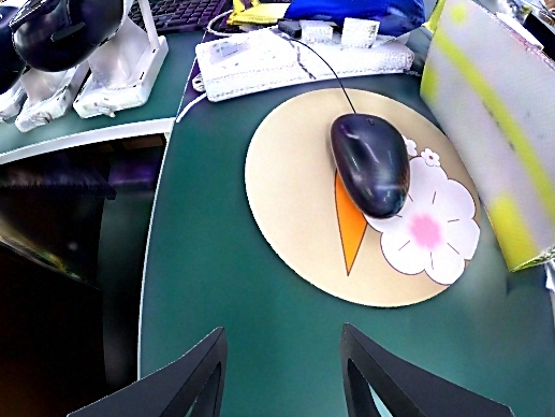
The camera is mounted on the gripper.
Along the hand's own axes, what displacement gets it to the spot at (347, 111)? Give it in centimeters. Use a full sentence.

The gripper should go 6.7 centimeters to the right, 10.3 centimeters up and 19.6 centimeters forward.

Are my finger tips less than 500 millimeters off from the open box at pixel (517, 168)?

yes

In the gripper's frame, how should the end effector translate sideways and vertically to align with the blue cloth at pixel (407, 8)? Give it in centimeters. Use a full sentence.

The gripper should go 14.2 centimeters to the right and 23.7 centimeters up.

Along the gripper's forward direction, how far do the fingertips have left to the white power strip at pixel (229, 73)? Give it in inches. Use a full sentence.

To be level with the white power strip at pixel (229, 73), the gripper must still advance 7.3 inches.

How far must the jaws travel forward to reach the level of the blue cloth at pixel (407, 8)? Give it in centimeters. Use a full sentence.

Only counting the approach direction, the blue cloth at pixel (407, 8) is forward of the fingertip plane by 20.2 centimeters.

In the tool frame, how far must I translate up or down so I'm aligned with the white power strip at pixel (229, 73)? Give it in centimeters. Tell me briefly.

Go 13.9 centimeters up.

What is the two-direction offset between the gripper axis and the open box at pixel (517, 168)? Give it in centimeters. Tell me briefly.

Move 19.5 centimeters to the right and 7.0 centimeters up.

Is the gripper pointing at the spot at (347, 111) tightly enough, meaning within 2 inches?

no

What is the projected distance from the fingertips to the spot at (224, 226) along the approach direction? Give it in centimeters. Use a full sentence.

The fingertips would draw even with the spot at (224, 226) after a forward move of 10.9 centimeters.

